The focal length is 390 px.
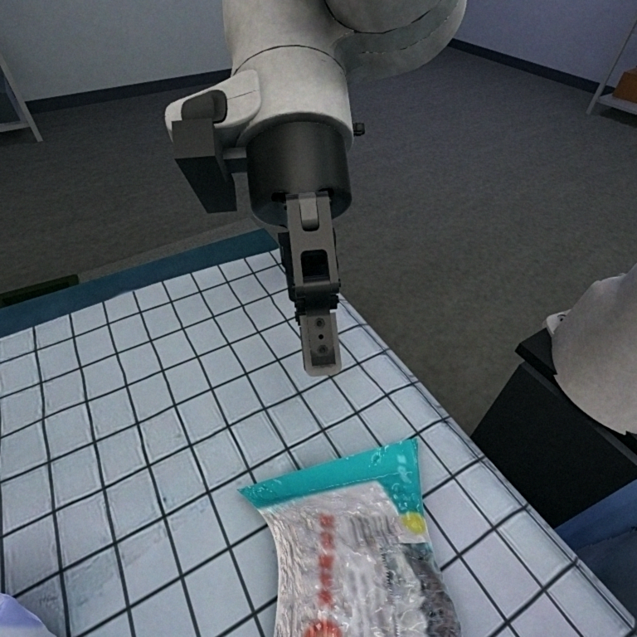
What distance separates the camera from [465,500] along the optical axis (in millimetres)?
331

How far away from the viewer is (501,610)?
11.07 inches

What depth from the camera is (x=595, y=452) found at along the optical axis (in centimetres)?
39.2

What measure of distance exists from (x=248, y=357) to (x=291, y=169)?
0.23 m

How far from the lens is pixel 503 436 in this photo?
501 mm

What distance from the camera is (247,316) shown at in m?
0.47

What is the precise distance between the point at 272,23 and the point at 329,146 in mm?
90

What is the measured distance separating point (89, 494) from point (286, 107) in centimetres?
33.8

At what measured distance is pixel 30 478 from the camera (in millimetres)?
336

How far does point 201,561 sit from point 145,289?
0.32 m

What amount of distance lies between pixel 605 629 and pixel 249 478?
279 millimetres

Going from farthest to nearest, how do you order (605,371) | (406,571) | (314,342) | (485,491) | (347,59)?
1. (605,371)
2. (485,491)
3. (347,59)
4. (406,571)
5. (314,342)

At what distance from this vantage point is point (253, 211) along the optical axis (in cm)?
28.4

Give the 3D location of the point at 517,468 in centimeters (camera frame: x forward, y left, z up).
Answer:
(50.0, -25.3, -19.0)

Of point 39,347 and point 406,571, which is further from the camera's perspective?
point 39,347

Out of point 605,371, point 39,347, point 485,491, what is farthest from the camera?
point 39,347

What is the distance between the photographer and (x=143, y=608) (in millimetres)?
278

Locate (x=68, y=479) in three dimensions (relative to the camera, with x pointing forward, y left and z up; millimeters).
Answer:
(336, 213, -138)

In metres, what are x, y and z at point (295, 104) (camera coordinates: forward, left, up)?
(0.252, 0.015, 0.137)

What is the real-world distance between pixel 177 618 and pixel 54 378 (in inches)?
10.23

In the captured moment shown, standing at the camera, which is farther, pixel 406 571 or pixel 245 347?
pixel 245 347

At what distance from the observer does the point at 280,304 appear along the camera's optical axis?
0.48 meters

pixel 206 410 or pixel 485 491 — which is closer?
pixel 485 491
